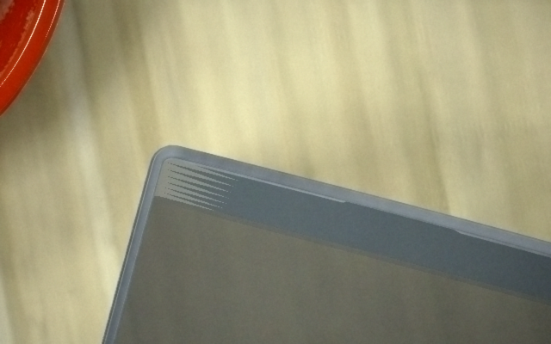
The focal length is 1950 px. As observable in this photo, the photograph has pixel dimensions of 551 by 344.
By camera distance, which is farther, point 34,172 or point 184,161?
point 34,172

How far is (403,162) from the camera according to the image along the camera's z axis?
0.603 metres

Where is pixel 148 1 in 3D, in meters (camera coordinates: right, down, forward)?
(-0.039, -0.052, 0.597)

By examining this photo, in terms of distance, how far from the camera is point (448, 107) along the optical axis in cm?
60.6

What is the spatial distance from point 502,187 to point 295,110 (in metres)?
0.069

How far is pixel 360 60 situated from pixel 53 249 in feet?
0.364

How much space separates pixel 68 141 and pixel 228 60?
0.180ft

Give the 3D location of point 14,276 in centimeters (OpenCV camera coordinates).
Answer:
(-7.8, 3.1, 58.6)

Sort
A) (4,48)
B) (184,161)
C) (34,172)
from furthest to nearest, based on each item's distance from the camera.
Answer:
(34,172), (4,48), (184,161)

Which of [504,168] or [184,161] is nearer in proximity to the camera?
[184,161]

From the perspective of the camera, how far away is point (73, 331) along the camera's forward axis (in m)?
0.587

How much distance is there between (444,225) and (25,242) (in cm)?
15.6

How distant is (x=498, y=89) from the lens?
0.608 meters

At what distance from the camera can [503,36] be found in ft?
2.000

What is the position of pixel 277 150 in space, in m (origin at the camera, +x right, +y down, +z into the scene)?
(0.001, -0.006, 0.598)

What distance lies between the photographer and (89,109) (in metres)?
0.592

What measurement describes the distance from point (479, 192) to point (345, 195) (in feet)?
0.429

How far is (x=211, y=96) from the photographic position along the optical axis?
59.7 centimetres

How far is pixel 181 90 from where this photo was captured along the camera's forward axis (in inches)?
23.47

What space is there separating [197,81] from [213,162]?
120mm

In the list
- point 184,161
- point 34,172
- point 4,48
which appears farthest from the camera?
point 34,172

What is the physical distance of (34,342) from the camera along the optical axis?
58.5cm
